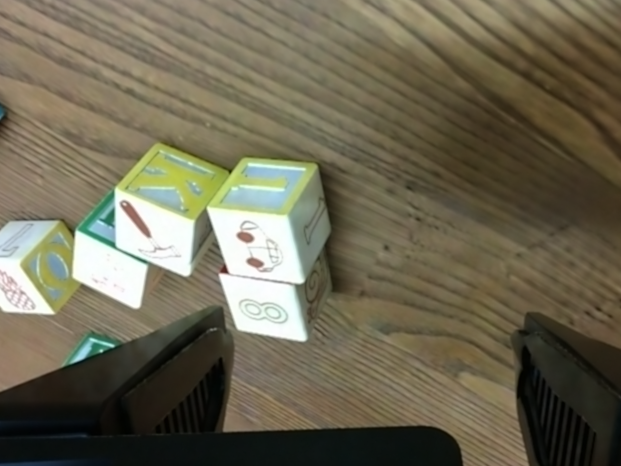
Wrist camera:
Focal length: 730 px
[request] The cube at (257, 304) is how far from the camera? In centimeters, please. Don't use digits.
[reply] twenty-seven centimetres
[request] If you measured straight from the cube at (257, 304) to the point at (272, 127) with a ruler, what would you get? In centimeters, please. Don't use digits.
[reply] six centimetres
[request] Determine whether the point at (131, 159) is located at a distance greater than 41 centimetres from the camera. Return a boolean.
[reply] false
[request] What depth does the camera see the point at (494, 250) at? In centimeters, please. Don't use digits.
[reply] twenty-five centimetres
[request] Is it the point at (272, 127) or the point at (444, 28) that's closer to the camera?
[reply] the point at (444, 28)
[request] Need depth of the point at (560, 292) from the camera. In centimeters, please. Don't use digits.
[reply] twenty-five centimetres
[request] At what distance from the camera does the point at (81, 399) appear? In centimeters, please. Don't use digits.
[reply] eleven centimetres
